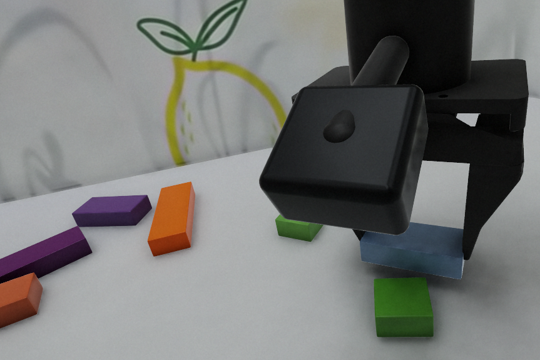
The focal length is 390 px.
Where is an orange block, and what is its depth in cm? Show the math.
Location: (172, 201)
Edges: (153, 217), (193, 220)
Size in the image = √((193 - 153)² + (220 - 217)²) = 40 px
Actual size ≈ 3.1 cm
Depth = focal length · actual size / size in the image = 390 · 3.1 / 40 = 30.2 cm
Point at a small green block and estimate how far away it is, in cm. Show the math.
Location: (394, 308)
Edges: (402, 278), (404, 337)
Size in the image = √((404 - 402)² + (337 - 278)²) = 59 px
Actual size ≈ 3.1 cm
Depth = focal length · actual size / size in the image = 390 · 3.1 / 59 = 20.5 cm
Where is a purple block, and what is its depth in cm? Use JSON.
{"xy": [137, 209], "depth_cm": 33.8}
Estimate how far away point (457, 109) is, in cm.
15.5
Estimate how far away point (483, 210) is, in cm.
17.8
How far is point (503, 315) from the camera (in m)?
0.204
